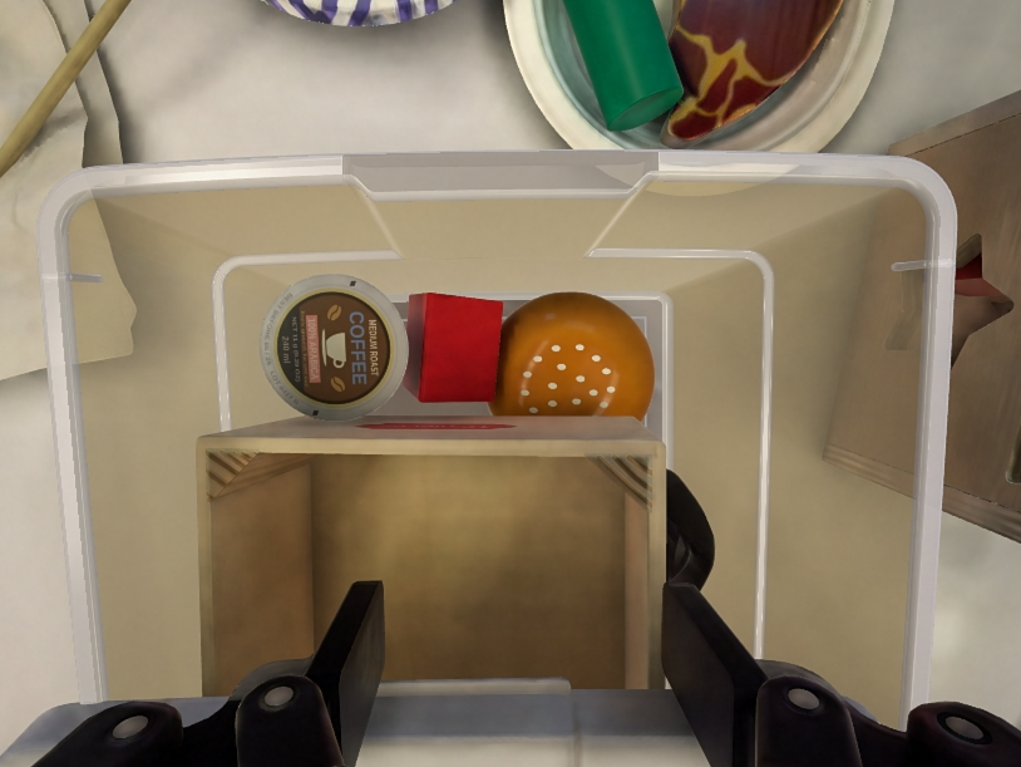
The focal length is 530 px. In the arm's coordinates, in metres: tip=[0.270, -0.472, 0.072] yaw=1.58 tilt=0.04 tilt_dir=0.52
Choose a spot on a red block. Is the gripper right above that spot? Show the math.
Red block: pixel (463, 369)
Going straight down, the gripper lands at: (504, 508)
Gap right in the image ≈ -0.015 m
Gap up in the image ≈ 0.051 m
Image right, in the arm's axes = (cos(yaw), sin(yaw)) = (cos(1.58), sin(1.58)) = (-0.009, 1.000)
Image up, in the arm's axes = (-sin(yaw), cos(yaw)) = (-1.000, -0.009)
Move = gap right × image right + gap up × image up = -0.015 × (-0.009, 1.000) + 0.051 × (-1.000, -0.009) = (-0.051, -0.015) m
Target = tip + move = (0.270, -0.472) + (-0.051, -0.015) = (0.219, -0.487) m
Distance to move = √((-0.051)² + (-0.015)²) = 0.053 m
Lined up (within 0.02 m)? 0.053 ≥ 0.02, so no
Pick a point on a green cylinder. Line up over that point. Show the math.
Green cylinder: pixel (642, 75)
Going straight down, the gripper lands at: (504, 508)
Gap right in the image ≈ 0.049 m
Gap up in the image ≈ 0.156 m
Image right, in the arm's axes = (cos(yaw), sin(yaw)) = (cos(1.58), sin(1.58)) = (-0.009, 1.000)
Image up, in the arm's axes = (-sin(yaw), cos(yaw)) = (-1.000, -0.009)
Move = gap right × image right + gap up × image up = 0.049 × (-0.009, 1.000) + 0.156 × (-1.000, -0.009) = (-0.156, 0.048) m
Target = tip + move = (0.270, -0.472) + (-0.156, 0.048) = (0.114, -0.424) m
Distance to move = √((-0.156)² + 0.048²) = 0.163 m
Lined up before the move (within 0.02 m)? 0.163 ≥ 0.02, so no
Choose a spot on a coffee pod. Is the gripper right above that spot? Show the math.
Coffee pod: pixel (322, 353)
Going straight down, the gripper lands at: (504, 508)
Gap right in the image ≈ -0.062 m
Gap up in the image ≈ 0.059 m
Image right, in the arm's axes = (cos(yaw), sin(yaw)) = (cos(1.58), sin(1.58)) = (-0.009, 1.000)
Image up, in the arm's axes = (-sin(yaw), cos(yaw)) = (-1.000, -0.009)
Move = gap right × image right + gap up × image up = -0.062 × (-0.009, 1.000) + 0.059 × (-1.000, -0.009) = (-0.058, -0.063) m
Target = tip + move = (0.270, -0.472) + (-0.058, -0.063) = (0.212, -0.535) m
Distance to move = √((-0.058)² + (-0.063)²) = 0.086 m
Lined up (within 0.02 m)? 0.086 ≥ 0.02, so no
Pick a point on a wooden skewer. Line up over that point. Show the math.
Wooden skewer: pixel (9, 158)
Going straight down, the gripper lands at: (504, 508)
Gap right in the image ≈ -0.186 m
Gap up in the image ≈ 0.131 m
Image right, in the arm's axes = (cos(yaw), sin(yaw)) = (cos(1.58), sin(1.58)) = (-0.009, 1.000)
Image up, in the arm's axes = (-sin(yaw), cos(yaw)) = (-1.000, -0.009)
Move = gap right × image right + gap up × image up = -0.186 × (-0.009, 1.000) + 0.131 × (-1.000, -0.009) = (-0.129, -0.187) m
Target = tip + move = (0.270, -0.472) + (-0.129, -0.187) = (0.141, -0.659) m
Distance to move = √((-0.129)² + (-0.187)²) = 0.227 m
Lined up before the move (within 0.02 m)? 0.227 ≥ 0.02, so no
